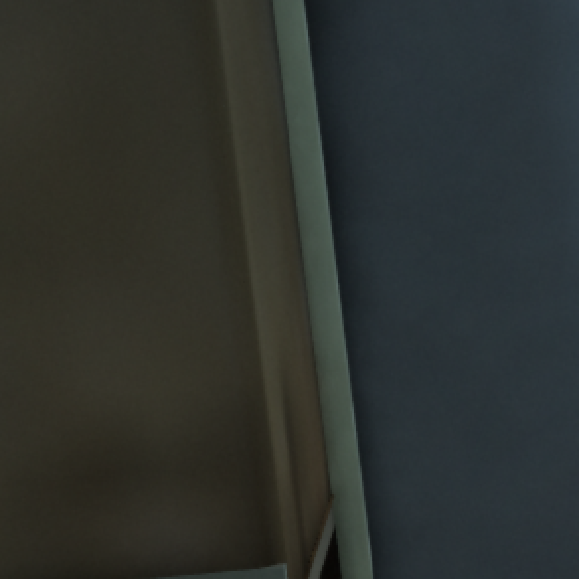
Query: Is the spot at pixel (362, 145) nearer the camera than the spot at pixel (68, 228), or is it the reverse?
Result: spot at pixel (68, 228)
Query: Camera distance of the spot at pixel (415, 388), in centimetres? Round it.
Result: 222
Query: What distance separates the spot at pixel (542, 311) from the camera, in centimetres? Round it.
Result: 219
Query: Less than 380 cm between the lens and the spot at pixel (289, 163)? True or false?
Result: true
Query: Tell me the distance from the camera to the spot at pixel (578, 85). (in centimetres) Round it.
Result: 216
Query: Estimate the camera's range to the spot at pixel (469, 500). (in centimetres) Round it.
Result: 222
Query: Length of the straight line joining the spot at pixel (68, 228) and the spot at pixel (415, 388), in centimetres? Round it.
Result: 74
